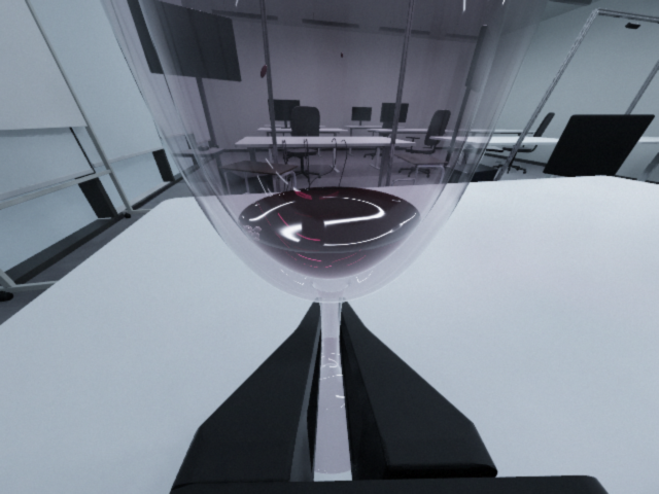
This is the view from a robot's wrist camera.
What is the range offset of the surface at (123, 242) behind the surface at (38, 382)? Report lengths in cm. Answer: 19.6
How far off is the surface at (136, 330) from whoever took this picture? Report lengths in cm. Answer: 22.0
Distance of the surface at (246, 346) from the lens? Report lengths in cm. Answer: 20.7
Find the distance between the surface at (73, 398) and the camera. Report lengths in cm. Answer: 16.7
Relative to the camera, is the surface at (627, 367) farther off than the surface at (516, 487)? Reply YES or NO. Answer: YES.
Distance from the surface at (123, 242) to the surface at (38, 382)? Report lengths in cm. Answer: 25.9
